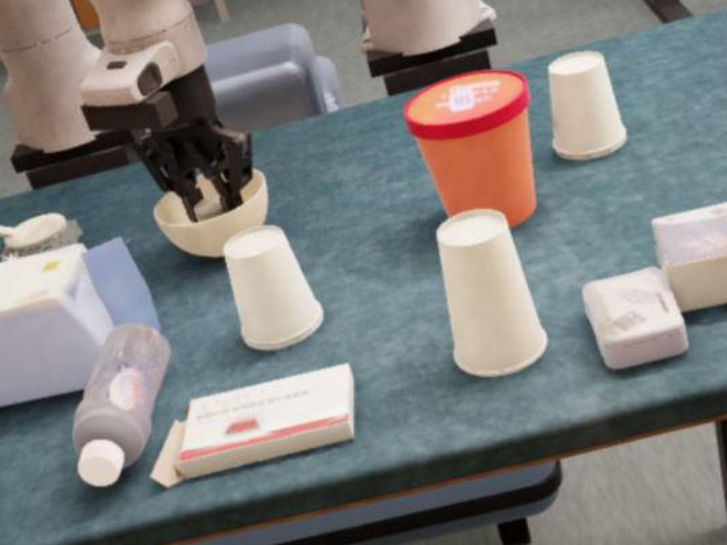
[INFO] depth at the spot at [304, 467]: 0.84 metres.
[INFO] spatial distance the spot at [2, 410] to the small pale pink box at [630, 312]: 0.56 metres.
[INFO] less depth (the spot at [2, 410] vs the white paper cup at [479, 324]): The white paper cup at [479, 324].
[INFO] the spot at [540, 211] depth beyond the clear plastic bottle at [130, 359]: 0.15 metres.
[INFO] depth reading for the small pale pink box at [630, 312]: 0.86 metres.
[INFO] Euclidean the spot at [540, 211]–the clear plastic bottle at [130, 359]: 0.41 metres.
